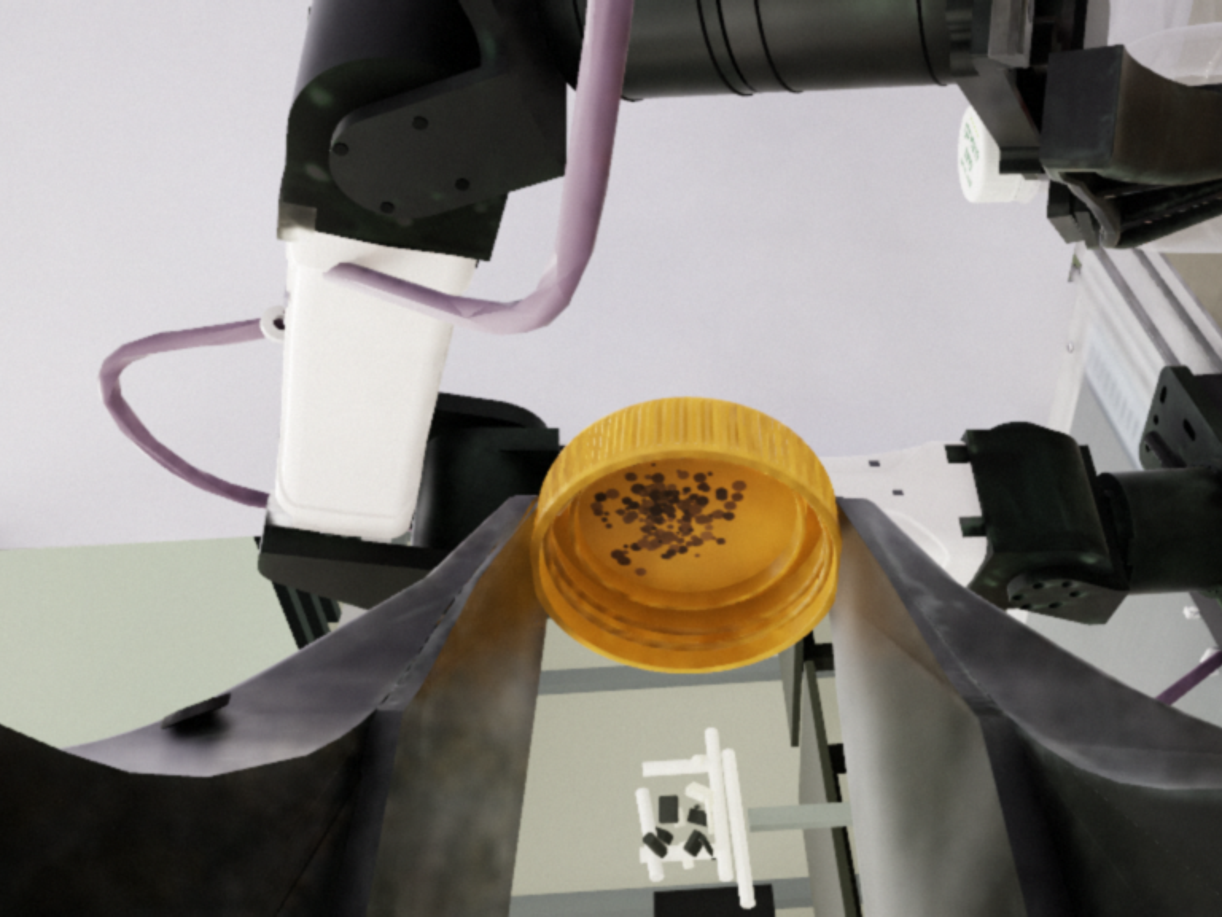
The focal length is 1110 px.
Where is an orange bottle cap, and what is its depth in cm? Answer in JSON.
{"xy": [657, 561], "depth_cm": 15.5}
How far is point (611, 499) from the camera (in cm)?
14.8
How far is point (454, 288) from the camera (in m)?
0.330
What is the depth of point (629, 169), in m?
0.758
